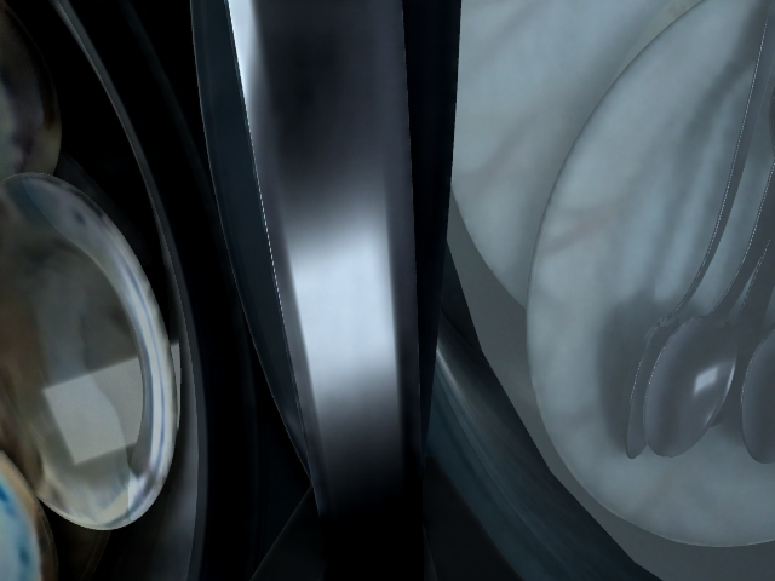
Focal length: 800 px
sideways move needed to align with the oval plate located at [160, 448], in mm?

73 to the left

How far forward until the jaws are level with the oval plate located at [160, 448], in mm?

126

